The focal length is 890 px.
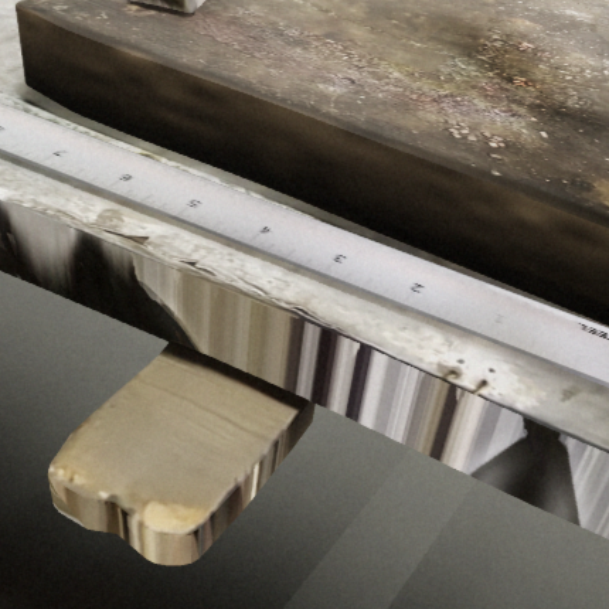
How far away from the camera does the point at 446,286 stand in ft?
0.869

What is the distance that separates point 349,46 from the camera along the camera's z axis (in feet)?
1.124

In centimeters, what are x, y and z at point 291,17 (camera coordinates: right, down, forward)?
(-0.4, -10.4, 35.6)

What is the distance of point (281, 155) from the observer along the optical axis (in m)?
0.297

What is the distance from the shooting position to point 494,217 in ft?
0.873

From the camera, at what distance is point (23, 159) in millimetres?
298

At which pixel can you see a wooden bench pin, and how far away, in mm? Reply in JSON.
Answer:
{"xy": [176, 415], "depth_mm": 249}

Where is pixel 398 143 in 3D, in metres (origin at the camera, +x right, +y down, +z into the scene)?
(0.029, -0.047, 0.277)

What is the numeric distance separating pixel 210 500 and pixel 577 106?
190 millimetres

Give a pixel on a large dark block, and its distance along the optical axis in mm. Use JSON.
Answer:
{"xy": [506, 174], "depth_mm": 268}

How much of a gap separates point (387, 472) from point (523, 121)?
10.17 inches

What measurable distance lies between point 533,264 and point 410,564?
23.8 centimetres

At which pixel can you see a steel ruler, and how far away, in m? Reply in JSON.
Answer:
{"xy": [538, 336], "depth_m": 0.250}

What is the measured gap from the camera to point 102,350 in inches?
22.45

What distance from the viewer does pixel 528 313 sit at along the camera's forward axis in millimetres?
258

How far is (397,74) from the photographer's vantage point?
0.326m

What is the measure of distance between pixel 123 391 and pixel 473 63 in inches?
7.18
